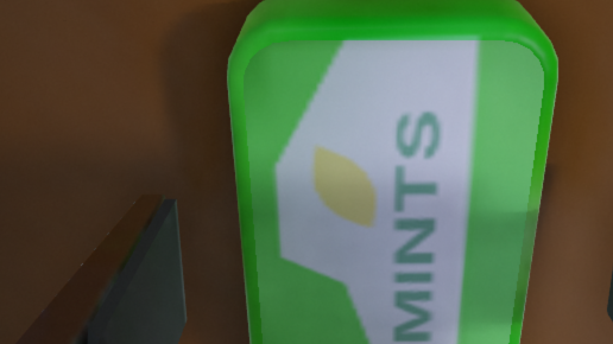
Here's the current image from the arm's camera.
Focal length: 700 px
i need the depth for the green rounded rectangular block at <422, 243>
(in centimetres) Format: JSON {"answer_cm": 12.2}
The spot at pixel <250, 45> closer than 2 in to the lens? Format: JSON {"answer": false}
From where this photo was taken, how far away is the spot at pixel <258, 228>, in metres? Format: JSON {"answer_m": 0.122}
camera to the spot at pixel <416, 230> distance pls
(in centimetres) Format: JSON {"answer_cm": 12.1}
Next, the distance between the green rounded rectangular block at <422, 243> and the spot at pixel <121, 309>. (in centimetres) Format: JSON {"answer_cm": 5.3}
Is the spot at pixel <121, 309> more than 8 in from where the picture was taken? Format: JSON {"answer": false}
